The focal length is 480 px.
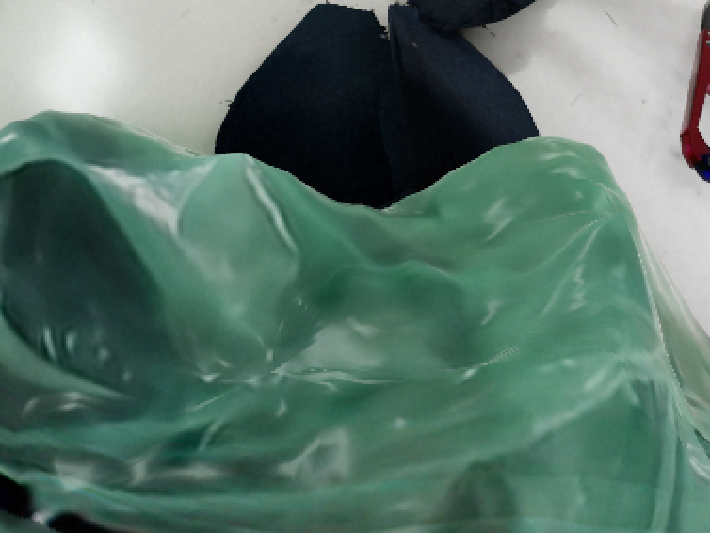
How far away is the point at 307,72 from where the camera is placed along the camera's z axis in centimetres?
12.9

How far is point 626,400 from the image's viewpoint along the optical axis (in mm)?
41

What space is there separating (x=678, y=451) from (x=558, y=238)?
0.032 m

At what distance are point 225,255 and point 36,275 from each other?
28 millimetres

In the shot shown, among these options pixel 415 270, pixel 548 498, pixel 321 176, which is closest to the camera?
pixel 548 498

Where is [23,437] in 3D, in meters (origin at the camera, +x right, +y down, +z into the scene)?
(-0.044, 0.023, 0.050)

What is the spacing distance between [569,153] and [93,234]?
72 millimetres

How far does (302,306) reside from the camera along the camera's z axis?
64 mm

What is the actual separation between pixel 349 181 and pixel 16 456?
0.097 meters

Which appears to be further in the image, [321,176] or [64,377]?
[321,176]

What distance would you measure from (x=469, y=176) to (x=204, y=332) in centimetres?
4.9

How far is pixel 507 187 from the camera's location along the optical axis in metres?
0.071

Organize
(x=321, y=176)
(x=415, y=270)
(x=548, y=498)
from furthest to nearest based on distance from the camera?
(x=321, y=176), (x=415, y=270), (x=548, y=498)

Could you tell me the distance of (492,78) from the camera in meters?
0.131

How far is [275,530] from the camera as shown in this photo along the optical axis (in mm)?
44

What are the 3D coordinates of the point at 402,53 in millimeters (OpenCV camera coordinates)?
(12, -56, 117)

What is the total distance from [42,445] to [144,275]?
2.7cm

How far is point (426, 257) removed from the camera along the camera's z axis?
0.071 metres

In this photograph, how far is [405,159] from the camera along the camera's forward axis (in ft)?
0.403

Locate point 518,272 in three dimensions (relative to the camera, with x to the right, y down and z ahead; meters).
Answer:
(0.022, 0.001, 0.061)

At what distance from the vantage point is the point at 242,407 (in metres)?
0.056

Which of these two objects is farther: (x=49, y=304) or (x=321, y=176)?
(x=321, y=176)

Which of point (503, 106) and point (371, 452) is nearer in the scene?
point (371, 452)
